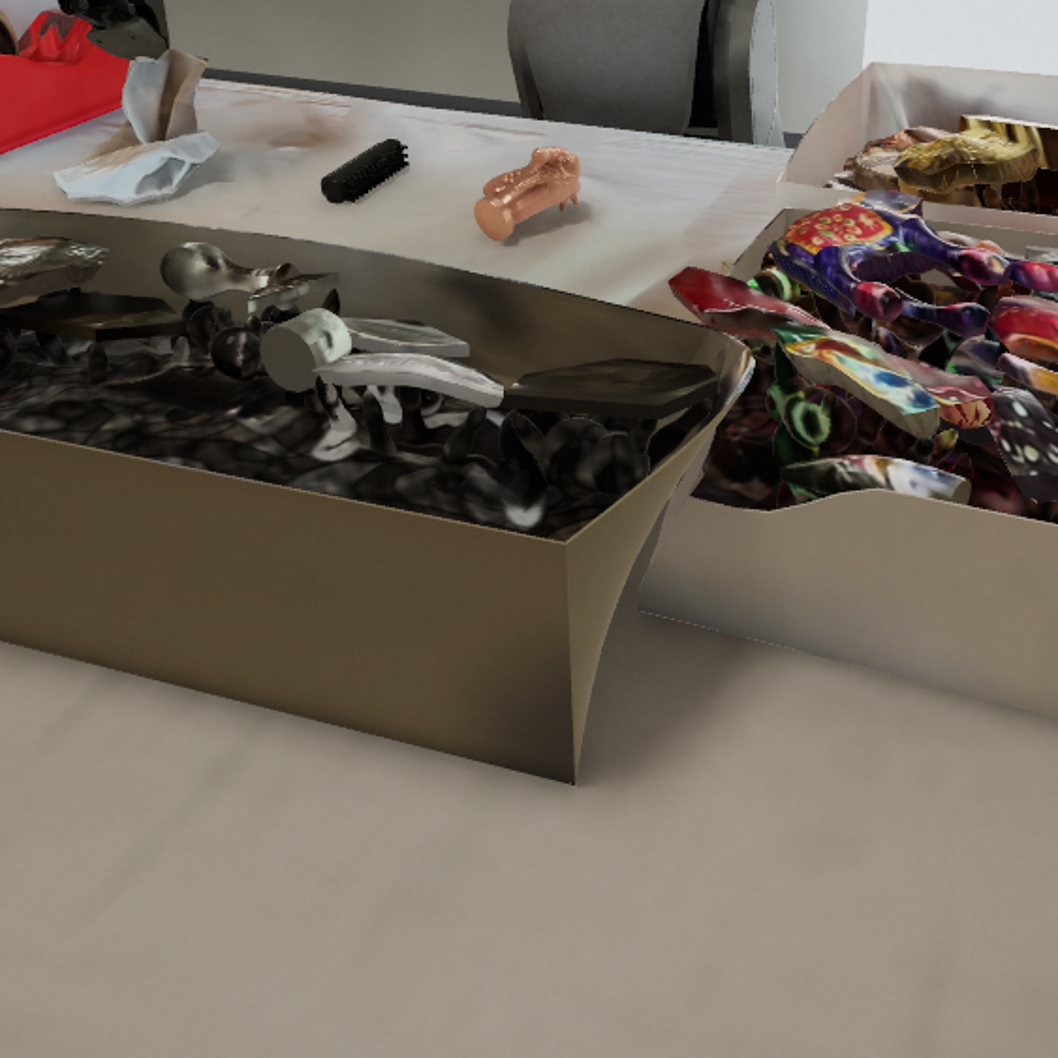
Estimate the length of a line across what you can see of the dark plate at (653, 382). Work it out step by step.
Real span ≈ 8.8 cm
Edge pixels: (518, 379), (713, 394)
Span in the image = √((713 − 518)² + (394 − 379)²) = 196 px
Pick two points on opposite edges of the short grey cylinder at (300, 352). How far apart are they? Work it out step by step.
Real span ≈ 4.1 cm
Edge pixels: (266, 370), (347, 329)
Span in the image = √((347 − 266)² + (370 − 329)²) = 91 px
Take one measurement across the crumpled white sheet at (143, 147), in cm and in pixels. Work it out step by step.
Real span ≈ 13.8 cm
Edge pixels: (108, 200), (205, 58)
Span in the image = √((205 − 108)² + (200 − 58)²) = 172 px
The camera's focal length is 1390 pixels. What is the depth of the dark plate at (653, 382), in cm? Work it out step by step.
Distance from the camera = focal length × real span ÷ span in the image = 1390 × 8.8 ÷ 196 = 62.4 cm
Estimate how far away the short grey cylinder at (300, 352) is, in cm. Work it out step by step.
Distance from the camera = focal length × real span ÷ span in the image = 1390 × 4.1 ÷ 91 = 62.6 cm
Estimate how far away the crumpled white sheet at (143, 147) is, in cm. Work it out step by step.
Distance from the camera = focal length × real span ÷ span in the image = 1390 × 13.8 ÷ 172 = 111.5 cm
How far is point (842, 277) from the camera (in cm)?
64.3
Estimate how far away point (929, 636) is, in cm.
58.3
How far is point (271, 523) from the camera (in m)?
0.525
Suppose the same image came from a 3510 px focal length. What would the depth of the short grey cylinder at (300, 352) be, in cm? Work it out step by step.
Distance from the camera = focal length × real span ÷ span in the image = 3510 × 4.1 ÷ 91 = 158.1 cm
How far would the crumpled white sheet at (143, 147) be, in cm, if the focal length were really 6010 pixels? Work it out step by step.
Distance from the camera = focal length × real span ÷ span in the image = 6010 × 13.8 ÷ 172 = 482.2 cm
